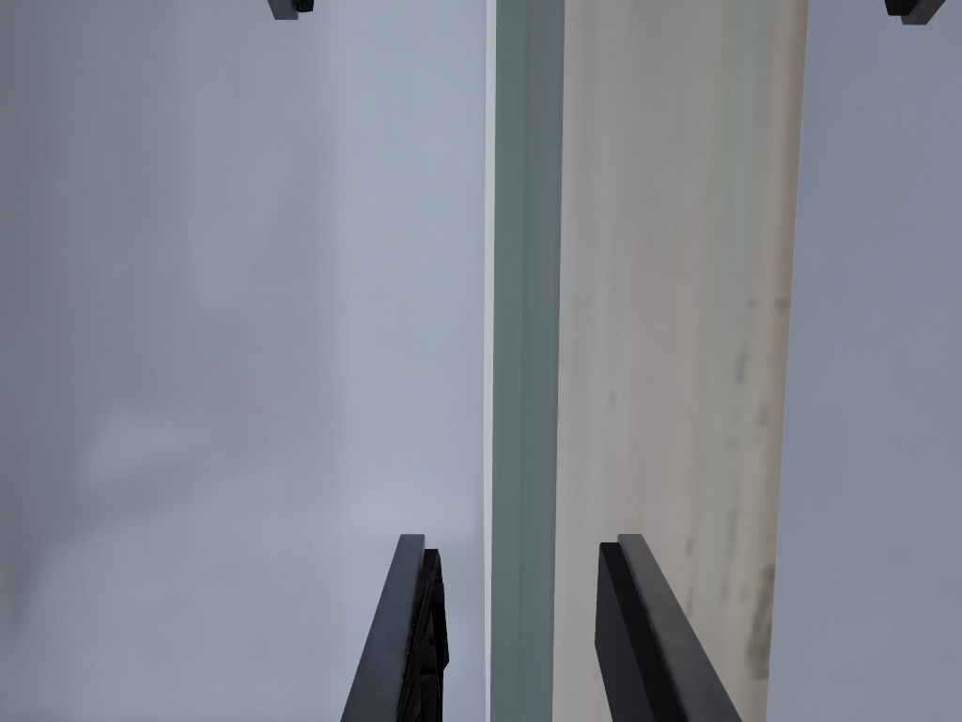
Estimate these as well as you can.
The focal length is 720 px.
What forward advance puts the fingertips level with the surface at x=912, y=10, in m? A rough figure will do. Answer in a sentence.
The forward offset of the surface at x=912, y=10 from the gripper's fingertips along the gripper's pointing direction is 0.03 m.
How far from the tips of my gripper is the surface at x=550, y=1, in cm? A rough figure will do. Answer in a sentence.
The straight-line distance between the gripper tips and the surface at x=550, y=1 is 9 cm.
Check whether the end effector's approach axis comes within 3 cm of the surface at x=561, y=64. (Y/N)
N
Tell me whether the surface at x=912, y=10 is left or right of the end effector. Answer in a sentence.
In this image, the surface at x=912, y=10 sits on the gripper's right.
